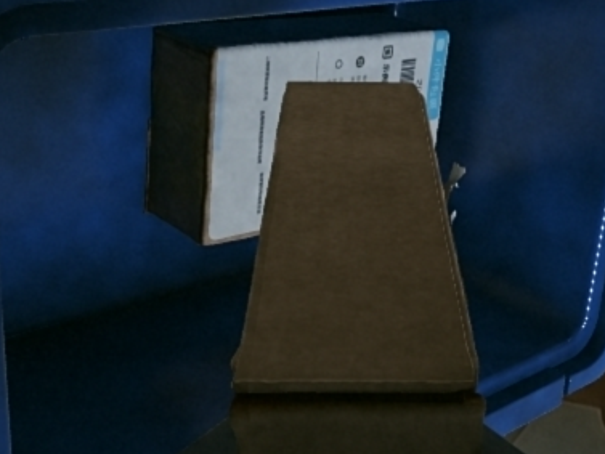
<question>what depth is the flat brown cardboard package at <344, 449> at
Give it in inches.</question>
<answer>5.0in</answer>
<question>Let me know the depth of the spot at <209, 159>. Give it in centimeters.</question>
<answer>37.4cm</answer>
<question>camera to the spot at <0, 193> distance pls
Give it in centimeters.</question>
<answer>37.4cm</answer>
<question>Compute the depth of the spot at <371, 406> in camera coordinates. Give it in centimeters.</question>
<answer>12.5cm</answer>
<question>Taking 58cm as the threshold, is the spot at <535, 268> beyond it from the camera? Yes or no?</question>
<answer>no</answer>
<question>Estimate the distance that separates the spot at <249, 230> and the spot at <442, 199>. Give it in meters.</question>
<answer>0.235m</answer>
